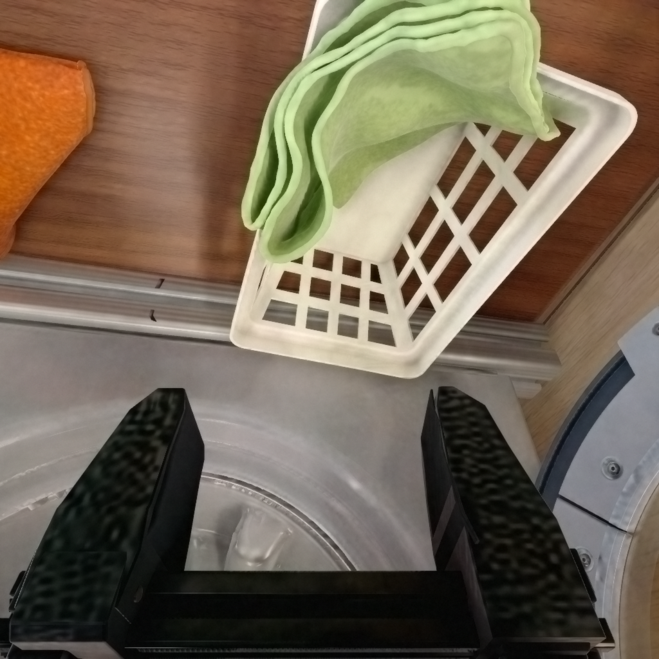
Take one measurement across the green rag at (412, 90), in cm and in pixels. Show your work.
Real span ≈ 7.8 cm
Edges: (251, 167), (540, 31)
Span in pixels = √((540 − 251)² + (167 − 31)²) = 319 px
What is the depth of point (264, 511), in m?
0.23
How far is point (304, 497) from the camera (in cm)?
22.7
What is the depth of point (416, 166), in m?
0.21
